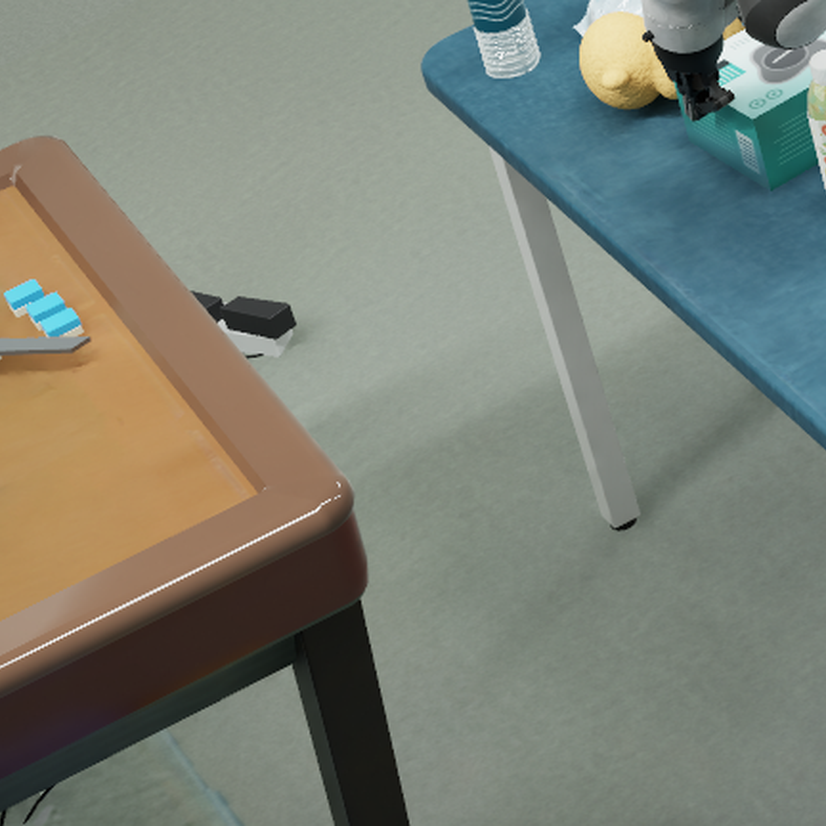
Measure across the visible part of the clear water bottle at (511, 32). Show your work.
Actual size ~ 6.5 cm
Edges: (478, 42), (531, 27)
Apparent size = sqrt((531 - 478)**2 + (42 - 27)**2) = 55 px
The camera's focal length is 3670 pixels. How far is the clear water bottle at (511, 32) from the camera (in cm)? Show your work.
Distance from the camera = focal length * actual size / apparent size = 3670 * 6.5 / 55 = 433.7 cm
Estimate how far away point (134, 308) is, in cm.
399.3
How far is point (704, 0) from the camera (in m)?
3.755
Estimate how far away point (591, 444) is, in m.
4.665
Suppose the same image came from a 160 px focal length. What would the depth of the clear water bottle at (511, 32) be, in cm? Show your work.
Distance from the camera = focal length * actual size / apparent size = 160 * 6.5 / 55 = 18.9 cm
